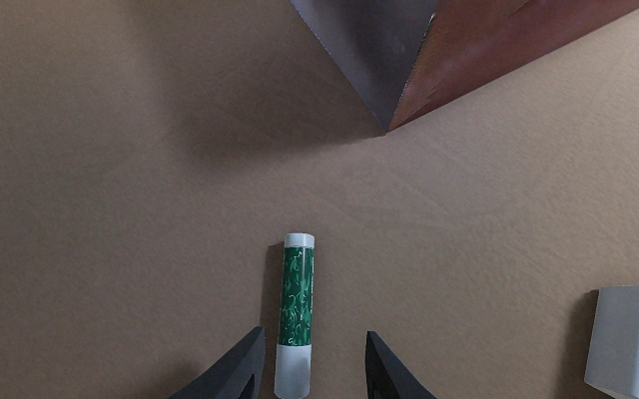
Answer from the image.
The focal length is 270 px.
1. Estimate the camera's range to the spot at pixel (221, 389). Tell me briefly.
Depth: 61 mm.
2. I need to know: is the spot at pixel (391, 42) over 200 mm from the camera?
No
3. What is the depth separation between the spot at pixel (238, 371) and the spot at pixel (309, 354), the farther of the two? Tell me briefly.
49 mm more distance.
